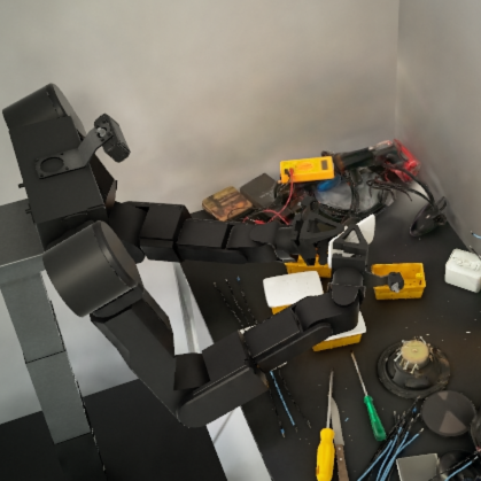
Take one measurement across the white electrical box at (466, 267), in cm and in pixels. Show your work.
Physical size ≈ 7.8 cm
Endpoints: (460, 286), (471, 253)
Size in pixels = √((471 − 460)² + (286 − 253)²) = 35 px
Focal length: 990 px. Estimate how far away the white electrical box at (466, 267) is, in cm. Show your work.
Depth = focal length × physical size ÷ size in pixels = 990 × 7.8 ÷ 35 = 220.6 cm
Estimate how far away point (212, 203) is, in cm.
232.3
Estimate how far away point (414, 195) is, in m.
2.35
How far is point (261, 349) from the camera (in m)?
1.77
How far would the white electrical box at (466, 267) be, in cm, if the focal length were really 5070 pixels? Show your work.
Depth = focal length × physical size ÷ size in pixels = 5070 × 7.8 ÷ 35 = 1129.9 cm
